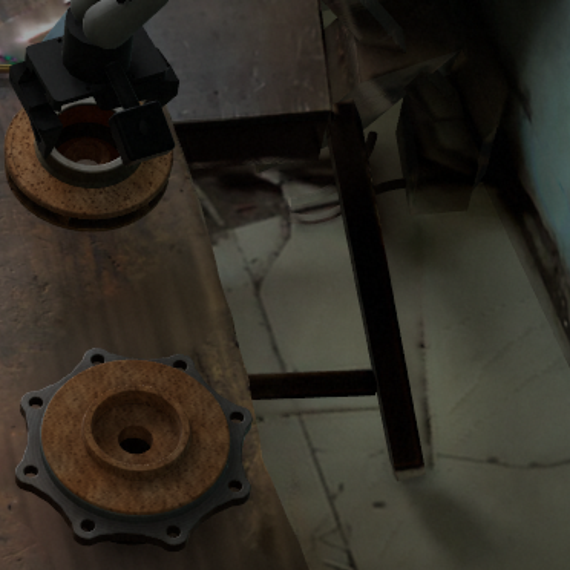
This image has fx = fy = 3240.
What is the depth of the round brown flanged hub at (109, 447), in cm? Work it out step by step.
Actual size ≈ 17.0 cm
Opposite edges: (27, 442), (241, 457)
Size in the image = √((241 - 27)² + (457 - 442)²) = 215 px
Depth = focal length · actual size / size in the image = 3240 · 17.0 / 215 = 256.2 cm
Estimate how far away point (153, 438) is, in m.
2.578
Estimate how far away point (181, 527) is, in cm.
253.7
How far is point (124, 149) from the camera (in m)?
2.592
